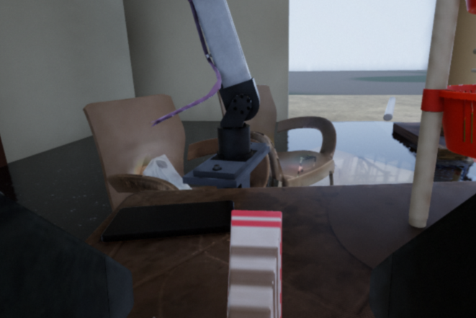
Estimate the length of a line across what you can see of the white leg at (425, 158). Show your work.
Actual span ≈ 13.6 cm
Edges: (416, 227), (432, 111)
Span in the image = √((432 − 416)² + (227 − 111)²) = 117 px
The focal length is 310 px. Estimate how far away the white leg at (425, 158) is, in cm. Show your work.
Depth = focal length × actual span ÷ span in the image = 310 × 13.6 ÷ 117 = 36.0 cm
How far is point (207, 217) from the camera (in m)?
0.38
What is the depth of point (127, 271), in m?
0.09
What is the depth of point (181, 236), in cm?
35.3
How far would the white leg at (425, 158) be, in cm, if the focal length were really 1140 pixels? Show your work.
Depth = focal length × actual span ÷ span in the image = 1140 × 13.6 ÷ 117 = 132.5 cm
